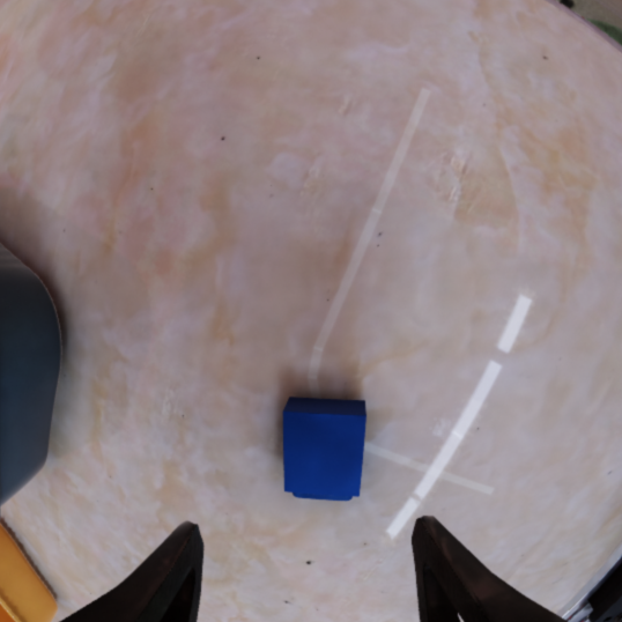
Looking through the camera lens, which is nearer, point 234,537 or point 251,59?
point 251,59

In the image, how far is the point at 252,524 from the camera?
0.156 metres

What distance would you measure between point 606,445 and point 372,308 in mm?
152

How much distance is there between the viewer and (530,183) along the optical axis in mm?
121

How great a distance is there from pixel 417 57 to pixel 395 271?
0.321ft

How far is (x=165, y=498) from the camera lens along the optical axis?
0.160 meters

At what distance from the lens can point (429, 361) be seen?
5.34 inches

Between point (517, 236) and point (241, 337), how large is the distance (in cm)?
12.4

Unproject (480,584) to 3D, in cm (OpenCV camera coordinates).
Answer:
(3.6, 5.6, 5.0)

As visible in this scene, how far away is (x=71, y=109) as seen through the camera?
0.140 m

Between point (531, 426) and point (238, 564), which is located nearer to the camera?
point (531, 426)

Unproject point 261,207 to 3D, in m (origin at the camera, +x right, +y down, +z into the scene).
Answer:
(-0.020, -0.042, 0.136)

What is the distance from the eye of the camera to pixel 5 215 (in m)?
0.153

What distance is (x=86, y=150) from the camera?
0.465ft

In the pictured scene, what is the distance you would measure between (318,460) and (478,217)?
117 millimetres

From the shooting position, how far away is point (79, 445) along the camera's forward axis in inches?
6.47

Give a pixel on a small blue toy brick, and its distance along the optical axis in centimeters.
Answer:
(328, 427), 12.7 centimeters
